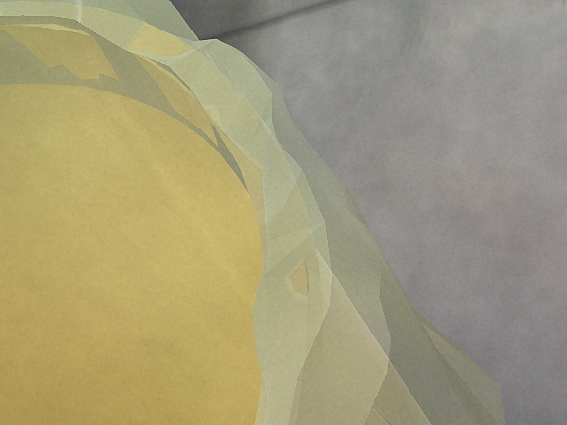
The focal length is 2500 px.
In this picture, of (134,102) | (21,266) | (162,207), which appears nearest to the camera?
(134,102)

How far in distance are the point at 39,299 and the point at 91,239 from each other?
0.028 metres

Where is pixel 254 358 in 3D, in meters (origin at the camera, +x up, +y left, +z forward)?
(-0.032, 0.006, 0.555)

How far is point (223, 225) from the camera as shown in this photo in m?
0.507

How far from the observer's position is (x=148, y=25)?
1.547 ft

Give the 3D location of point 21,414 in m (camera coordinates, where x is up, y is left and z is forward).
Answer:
(-0.048, 0.062, 0.590)

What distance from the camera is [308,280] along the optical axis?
1.331ft

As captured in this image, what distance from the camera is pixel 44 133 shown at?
519mm

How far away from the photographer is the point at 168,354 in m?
0.569

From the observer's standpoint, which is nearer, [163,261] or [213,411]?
[163,261]

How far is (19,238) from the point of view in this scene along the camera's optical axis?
0.550 meters

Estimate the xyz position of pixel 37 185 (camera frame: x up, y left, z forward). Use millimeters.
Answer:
(6, 52, 535)

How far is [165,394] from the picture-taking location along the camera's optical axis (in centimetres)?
58.1

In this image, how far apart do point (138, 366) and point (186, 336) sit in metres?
0.020

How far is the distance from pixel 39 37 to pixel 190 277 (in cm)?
7.4

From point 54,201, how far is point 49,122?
1.09 inches

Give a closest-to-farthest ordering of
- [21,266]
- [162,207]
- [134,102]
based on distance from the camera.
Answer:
[134,102]
[162,207]
[21,266]

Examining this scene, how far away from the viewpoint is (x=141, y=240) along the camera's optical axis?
53.6 cm

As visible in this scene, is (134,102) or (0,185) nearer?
(134,102)

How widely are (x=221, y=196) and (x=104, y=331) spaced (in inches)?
3.42

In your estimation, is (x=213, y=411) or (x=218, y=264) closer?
(x=218, y=264)

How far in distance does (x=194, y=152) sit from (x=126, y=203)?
0.047 m

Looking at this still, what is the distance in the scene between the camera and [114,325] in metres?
0.566
